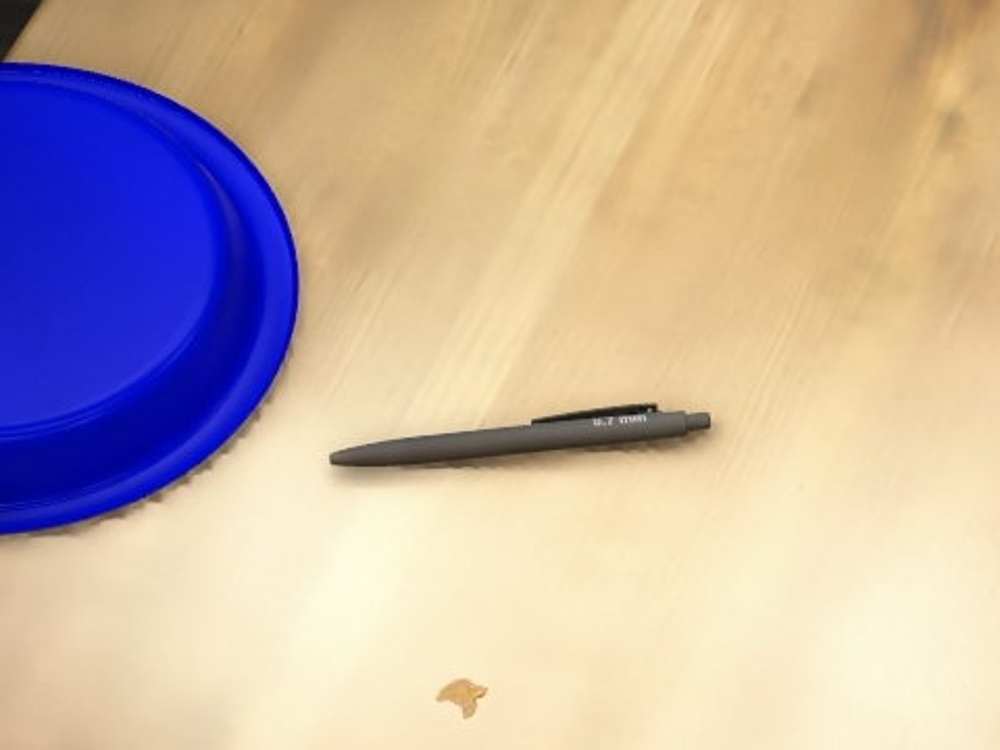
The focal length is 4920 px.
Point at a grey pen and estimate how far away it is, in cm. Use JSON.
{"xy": [407, 448], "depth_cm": 175.5}
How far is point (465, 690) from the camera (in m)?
1.703
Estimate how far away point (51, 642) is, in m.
1.709
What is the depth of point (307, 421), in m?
1.773
